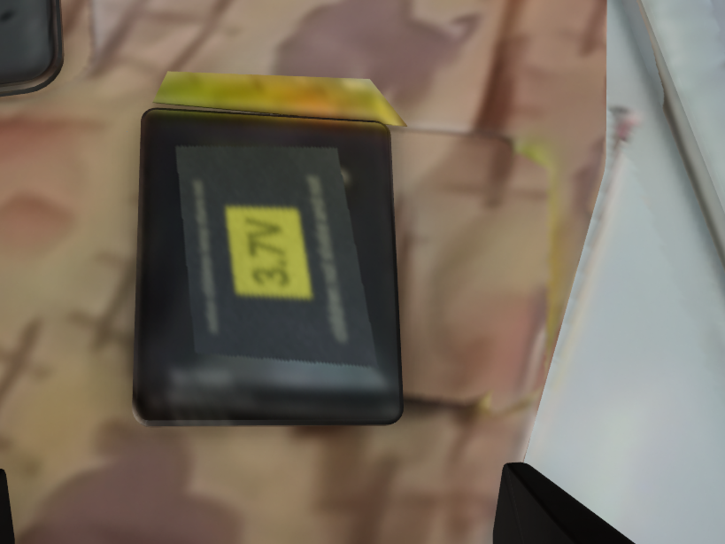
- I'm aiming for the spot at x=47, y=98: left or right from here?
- Left
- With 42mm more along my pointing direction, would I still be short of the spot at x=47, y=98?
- Yes
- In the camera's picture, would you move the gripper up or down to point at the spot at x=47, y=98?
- Up
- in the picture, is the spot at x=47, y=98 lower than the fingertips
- No
